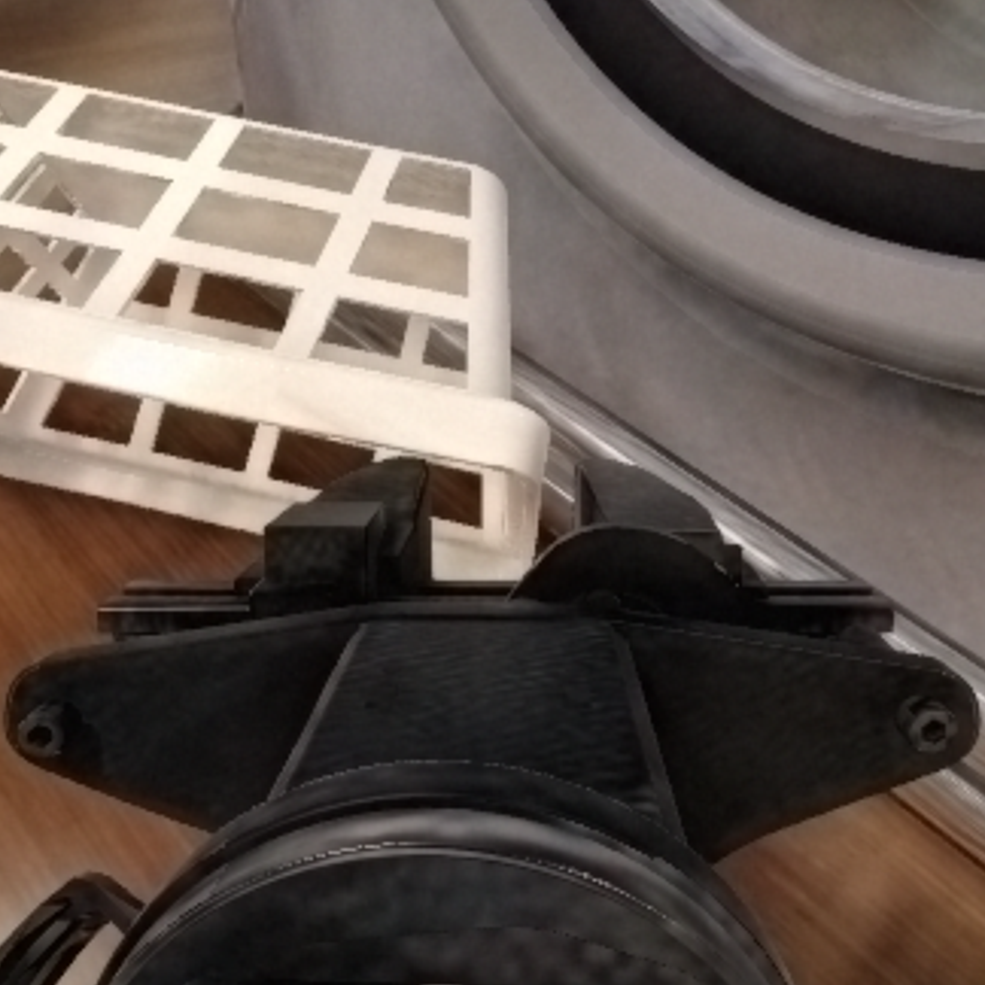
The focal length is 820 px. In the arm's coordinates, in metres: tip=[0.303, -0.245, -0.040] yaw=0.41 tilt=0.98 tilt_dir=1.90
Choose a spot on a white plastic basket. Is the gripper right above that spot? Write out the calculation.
White plastic basket: pixel (226, 202)
Where the gripper would land: (484, 691)
Gap right in the picture ≈ -0.067 m
Gap up in the picture ≈ 0.075 m
Picture right, in the arm's axes = (cos(yaw), sin(yaw)) = (cos(0.41), sin(0.41)) = (0.917, 0.399)
Picture up, in the arm's axes = (-sin(yaw), cos(yaw)) = (-0.399, 0.917)
Move = gap right * picture right + gap up * picture up = -0.067 * (0.917, 0.399) + 0.075 * (-0.399, 0.917) = (-0.091, 0.042) m
Target = tip + move = (0.303, -0.245) + (-0.091, 0.042) = (0.212, -0.203) m
Distance to move = sqrt((-0.091)^2 + 0.042^2) = 0.100 m
Lined up (within 0.02 m)? 0.100 >= 0.02, so no
